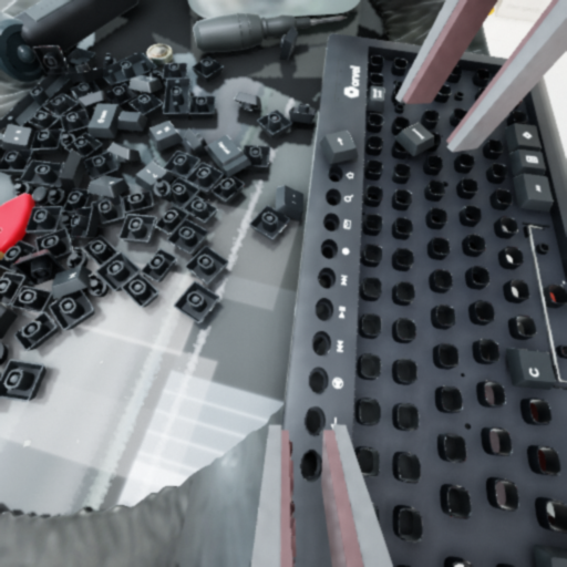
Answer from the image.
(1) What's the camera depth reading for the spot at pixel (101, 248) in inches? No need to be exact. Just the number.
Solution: 7
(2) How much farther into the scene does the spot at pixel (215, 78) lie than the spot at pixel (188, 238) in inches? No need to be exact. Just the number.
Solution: 3
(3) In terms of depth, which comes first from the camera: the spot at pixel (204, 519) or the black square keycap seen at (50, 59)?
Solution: spot at pixel (204, 519)
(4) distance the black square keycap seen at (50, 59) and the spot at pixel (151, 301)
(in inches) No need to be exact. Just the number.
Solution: 8
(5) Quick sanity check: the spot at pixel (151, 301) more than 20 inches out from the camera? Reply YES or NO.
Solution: NO.
